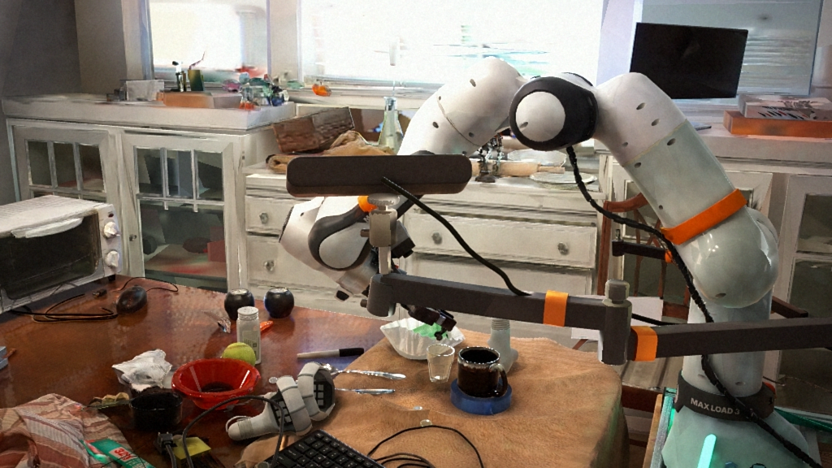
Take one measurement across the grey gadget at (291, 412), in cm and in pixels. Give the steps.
True span ≈ 9.7 cm
Edges: (277, 379), (301, 435)
Span in pixels = √((301 - 277)² + (435 - 379)²) = 61 px
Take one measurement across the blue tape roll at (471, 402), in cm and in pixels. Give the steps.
True span ≈ 10.6 cm
Edges: (450, 394), (510, 401)
Span in pixels = √((510 - 450)² + (401 - 394)²) = 60 px
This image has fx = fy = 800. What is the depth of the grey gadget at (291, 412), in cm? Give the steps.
Depth = focal length × true span / span in pixels = 800 × 9.7 / 61 = 127.2 cm
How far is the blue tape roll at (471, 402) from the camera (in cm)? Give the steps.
Depth = focal length × true span / span in pixels = 800 × 10.6 / 60 = 141.3 cm
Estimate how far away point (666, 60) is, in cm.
261.8
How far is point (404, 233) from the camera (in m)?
1.38
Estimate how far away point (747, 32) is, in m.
2.53
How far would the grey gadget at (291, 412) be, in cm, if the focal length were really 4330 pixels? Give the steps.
Depth = focal length × true span / span in pixels = 4330 × 9.7 / 61 = 688.5 cm
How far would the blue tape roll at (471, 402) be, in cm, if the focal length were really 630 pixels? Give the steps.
Depth = focal length × true span / span in pixels = 630 × 10.6 / 60 = 111.3 cm
